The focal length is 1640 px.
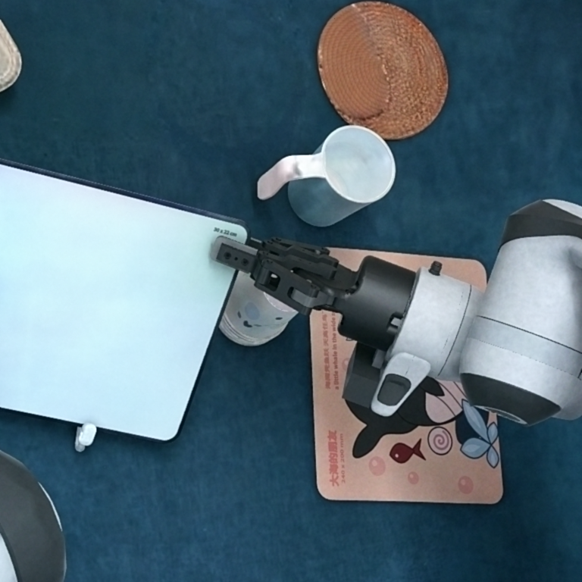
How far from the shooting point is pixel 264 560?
1528mm

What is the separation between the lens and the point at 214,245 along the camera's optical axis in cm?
141.8

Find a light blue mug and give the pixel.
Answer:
[343,175]

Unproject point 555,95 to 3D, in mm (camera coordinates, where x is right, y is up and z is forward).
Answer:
(291, 214, 1802)

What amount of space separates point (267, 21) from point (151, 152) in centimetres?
20.2

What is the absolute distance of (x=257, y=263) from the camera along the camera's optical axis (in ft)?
4.613

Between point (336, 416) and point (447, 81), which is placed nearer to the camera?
point (336, 416)

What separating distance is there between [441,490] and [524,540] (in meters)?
0.104

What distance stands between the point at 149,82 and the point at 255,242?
0.260 meters

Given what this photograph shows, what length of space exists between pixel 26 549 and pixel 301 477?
0.693 metres

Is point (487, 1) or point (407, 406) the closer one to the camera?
point (407, 406)

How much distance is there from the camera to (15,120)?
154.6cm

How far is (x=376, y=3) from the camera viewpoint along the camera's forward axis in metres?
1.733

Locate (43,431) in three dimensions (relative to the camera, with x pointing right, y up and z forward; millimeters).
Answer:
(-223, -127, 1478)

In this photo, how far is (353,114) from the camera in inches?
66.40

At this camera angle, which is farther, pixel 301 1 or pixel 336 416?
pixel 301 1

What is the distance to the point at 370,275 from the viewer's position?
1.403 metres

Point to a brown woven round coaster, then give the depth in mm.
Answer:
(382, 68), 1715 mm

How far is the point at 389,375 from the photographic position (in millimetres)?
1416
